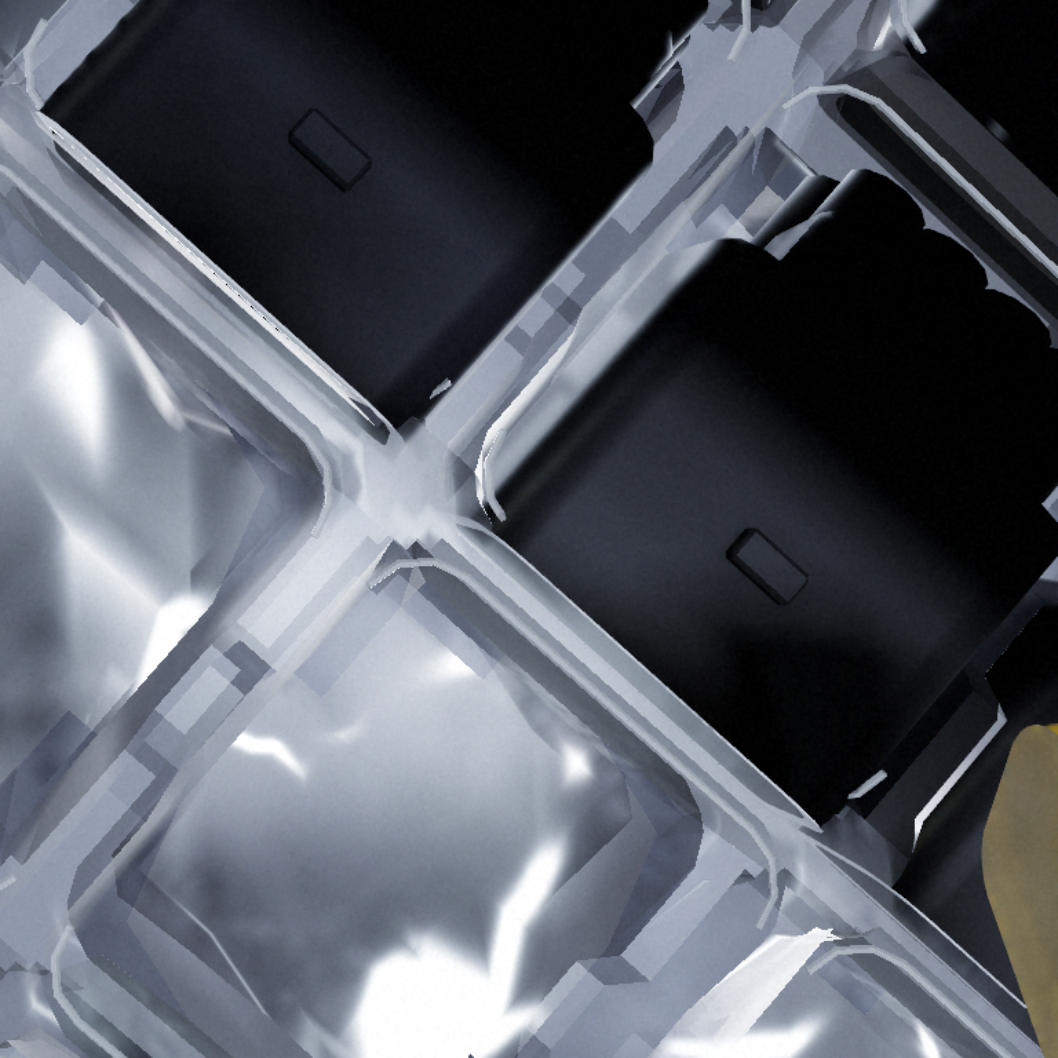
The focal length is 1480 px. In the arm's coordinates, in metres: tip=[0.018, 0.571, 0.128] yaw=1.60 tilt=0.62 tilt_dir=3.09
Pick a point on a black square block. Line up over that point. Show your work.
Black square block: at (823, 430)
Going straight down, the gripper lands at: (248, 703)
Offset right in the picture: about 0.058 m
Offset up in the picture: about 0.025 m
Picture right, in the arm's axes = (cos(yaw), sin(yaw)) = (cos(1.60), sin(1.60)) = (-0.029, 1.000)
Picture up, in the arm's axes = (-sin(yaw), cos(yaw)) = (-1.000, -0.029)
Move = offset right * picture right + offset up * picture up = 0.058 * (-0.029, 1.000) + 0.025 * (-1.000, -0.029) = (-0.027, 0.057) m
Target = tip + move = (0.018, 0.571) + (-0.027, 0.057) = (-0.009, 0.628) m
Length of the move = sqrt((-0.027)^2 + 0.057^2) = 0.063 m
Lined up before moving (within 0.02 m)? 0.063 >= 0.02, so no
